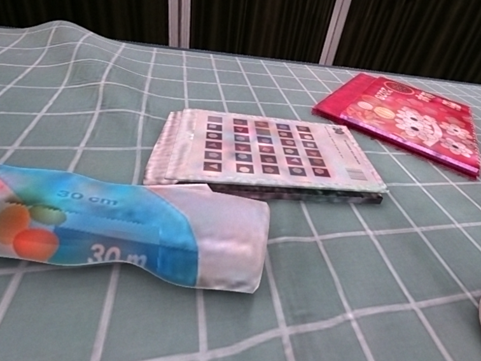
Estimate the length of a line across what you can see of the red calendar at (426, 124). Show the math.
Real span ≈ 17.9 cm
Edge pixels: (339, 88), (478, 146)
Apparent span = sqrt((478 - 339)^2 + (146 - 88)^2) = 151 px
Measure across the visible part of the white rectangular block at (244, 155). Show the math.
Real span ≈ 16.9 cm
Edge pixels: (154, 145), (375, 171)
Apparent span = sqrt((375 - 154)^2 + (171 - 145)^2) = 223 px
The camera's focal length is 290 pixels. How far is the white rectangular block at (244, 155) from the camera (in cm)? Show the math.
Distance = focal length * real span / apparent span = 290 * 16.9 / 223 = 22.0 cm
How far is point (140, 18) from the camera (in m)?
0.71
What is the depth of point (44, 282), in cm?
12.9
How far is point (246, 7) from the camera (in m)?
0.83
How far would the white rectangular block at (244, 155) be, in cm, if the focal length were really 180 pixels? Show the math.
Distance = focal length * real span / apparent span = 180 * 16.9 / 223 = 13.6 cm
